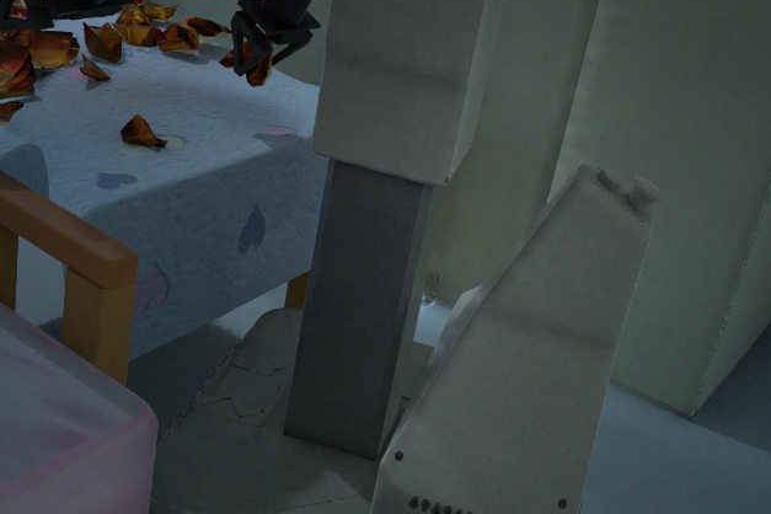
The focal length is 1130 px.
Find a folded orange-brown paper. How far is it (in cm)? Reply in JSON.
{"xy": [208, 26], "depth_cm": 179.8}
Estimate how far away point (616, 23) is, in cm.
199.4
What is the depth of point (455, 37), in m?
1.15
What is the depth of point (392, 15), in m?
1.15
